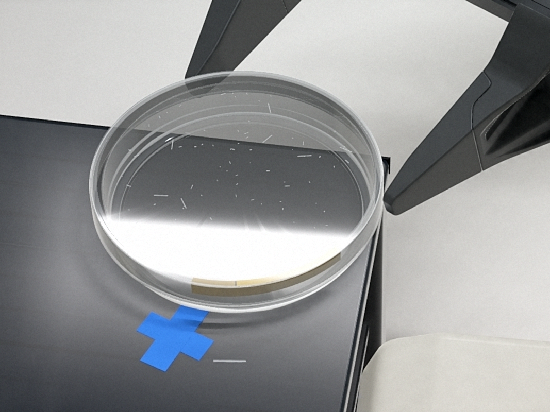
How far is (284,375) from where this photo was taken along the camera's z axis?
1.684 ft

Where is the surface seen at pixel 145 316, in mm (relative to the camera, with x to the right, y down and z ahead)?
(-40, 34, 530)

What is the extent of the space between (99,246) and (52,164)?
0.133 feet

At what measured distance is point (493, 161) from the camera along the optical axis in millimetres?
556

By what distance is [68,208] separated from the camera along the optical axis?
0.560m

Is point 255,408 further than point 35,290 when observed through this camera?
No

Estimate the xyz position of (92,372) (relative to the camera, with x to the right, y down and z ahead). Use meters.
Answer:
(-0.055, 0.050, 0.516)

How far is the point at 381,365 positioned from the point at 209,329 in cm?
27.4

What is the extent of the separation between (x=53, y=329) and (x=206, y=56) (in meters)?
0.109

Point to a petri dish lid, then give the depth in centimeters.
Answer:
(222, 179), 53.8 centimeters

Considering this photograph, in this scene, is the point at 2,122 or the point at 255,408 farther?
the point at 2,122

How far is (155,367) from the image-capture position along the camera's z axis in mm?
516

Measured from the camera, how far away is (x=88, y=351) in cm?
52.1

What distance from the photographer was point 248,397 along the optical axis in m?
0.508

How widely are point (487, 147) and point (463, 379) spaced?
0.307m

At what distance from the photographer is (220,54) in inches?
22.67

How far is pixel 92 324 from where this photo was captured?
528mm
